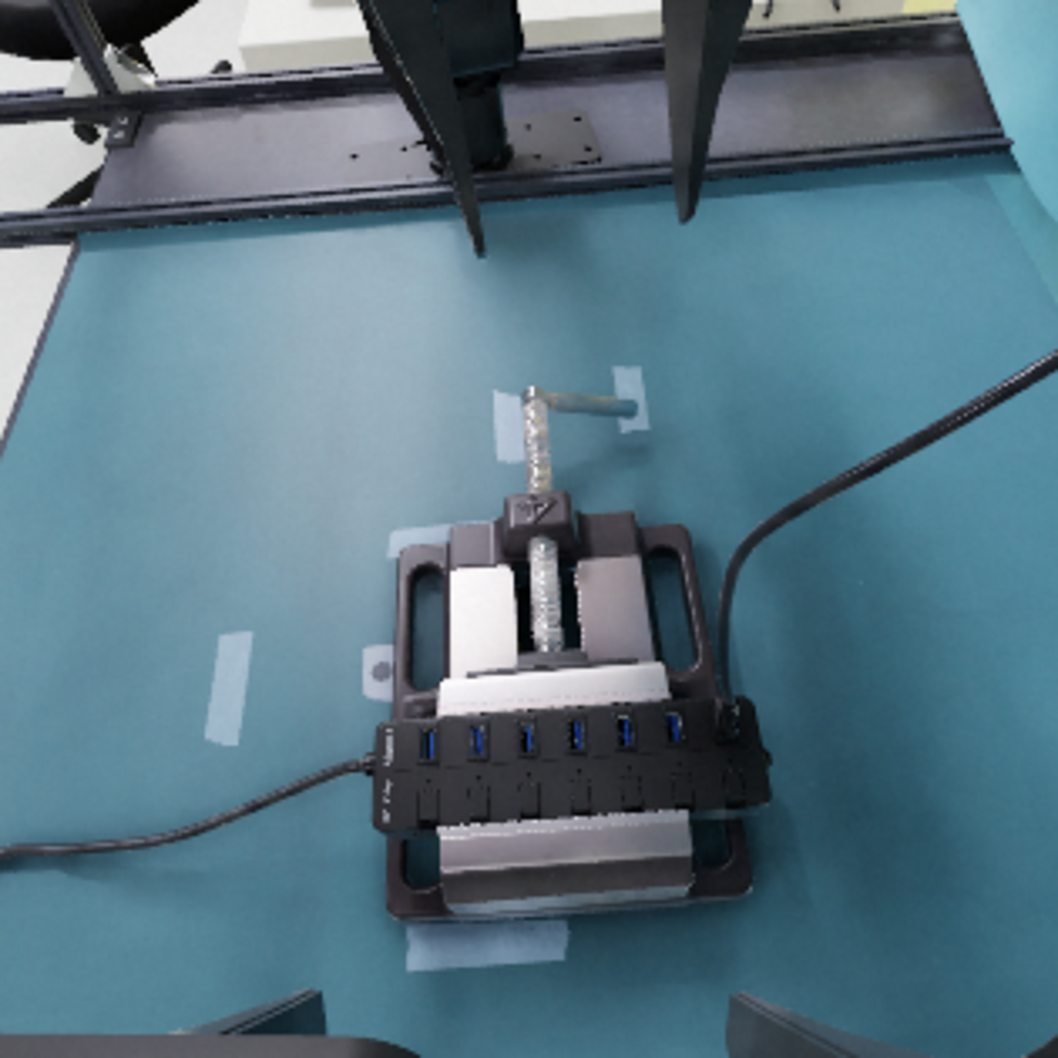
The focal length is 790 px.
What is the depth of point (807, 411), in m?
0.484
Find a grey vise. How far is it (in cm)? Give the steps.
Location: (529, 539)
Edge pixels: (396, 558), (691, 538)
Apparent size = √((691 - 396)² + (558 - 538)²) = 296 px
Actual size ≈ 16.3 cm
Distance from the camera = focal length · actual size / apparent size = 790 · 16.3 / 296 = 43.5 cm
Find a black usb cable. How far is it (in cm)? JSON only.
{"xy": [908, 448], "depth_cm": 16.3}
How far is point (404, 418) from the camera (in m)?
0.500
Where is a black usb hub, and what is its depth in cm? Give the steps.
Location: (676, 774)
Edge pixels: (373, 781), (768, 754)
Apparent size = √((768 - 373)² + (781 - 754)²) = 396 px
Actual size ≈ 16.4 cm
Distance from the camera = focal length · actual size / apparent size = 790 · 16.4 / 396 = 32.7 cm
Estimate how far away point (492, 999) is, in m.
0.336
